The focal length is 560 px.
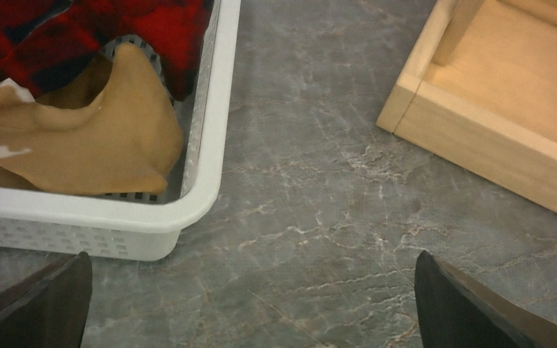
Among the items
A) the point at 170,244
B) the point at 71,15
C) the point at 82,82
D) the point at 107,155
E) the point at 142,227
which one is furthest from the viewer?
the point at 82,82

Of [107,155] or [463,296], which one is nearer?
[463,296]

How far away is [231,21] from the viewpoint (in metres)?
0.341

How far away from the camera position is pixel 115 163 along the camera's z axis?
0.300m

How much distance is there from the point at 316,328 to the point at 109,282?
0.441ft

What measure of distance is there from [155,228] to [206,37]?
21.9 centimetres

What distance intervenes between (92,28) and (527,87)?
0.385 meters

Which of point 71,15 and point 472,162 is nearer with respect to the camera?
point 71,15

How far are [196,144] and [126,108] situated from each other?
45 millimetres

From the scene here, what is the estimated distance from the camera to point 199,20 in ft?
1.093

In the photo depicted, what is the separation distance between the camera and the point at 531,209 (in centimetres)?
43.9

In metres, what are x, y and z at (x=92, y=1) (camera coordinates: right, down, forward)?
(-0.090, -0.084, 0.272)

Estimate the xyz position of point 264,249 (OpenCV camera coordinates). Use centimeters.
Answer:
(-0.9, 5.2, 38.3)

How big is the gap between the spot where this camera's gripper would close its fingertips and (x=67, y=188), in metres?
0.162

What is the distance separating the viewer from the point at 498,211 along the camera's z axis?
17.04 inches

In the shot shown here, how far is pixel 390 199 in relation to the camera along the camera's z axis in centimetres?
42.2

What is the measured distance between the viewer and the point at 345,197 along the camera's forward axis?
16.40 inches

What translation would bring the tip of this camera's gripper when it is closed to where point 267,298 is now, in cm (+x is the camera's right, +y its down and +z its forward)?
(-0.1, 6.2, 22.3)

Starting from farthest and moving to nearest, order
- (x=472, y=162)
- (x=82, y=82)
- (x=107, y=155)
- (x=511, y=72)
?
(x=511, y=72), (x=472, y=162), (x=82, y=82), (x=107, y=155)

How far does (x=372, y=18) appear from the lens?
529mm

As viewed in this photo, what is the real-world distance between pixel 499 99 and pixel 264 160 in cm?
22.4

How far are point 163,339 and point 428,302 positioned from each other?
0.237 metres

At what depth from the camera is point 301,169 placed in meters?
0.423

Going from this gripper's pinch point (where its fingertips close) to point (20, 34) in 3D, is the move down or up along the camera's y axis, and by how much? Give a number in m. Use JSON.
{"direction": "up", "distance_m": 0.096}

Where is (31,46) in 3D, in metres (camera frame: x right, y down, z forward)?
(-0.132, -0.068, 0.299)

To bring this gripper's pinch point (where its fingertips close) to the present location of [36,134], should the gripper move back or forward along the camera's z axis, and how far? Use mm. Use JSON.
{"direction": "forward", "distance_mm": 160}

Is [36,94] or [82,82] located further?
[82,82]
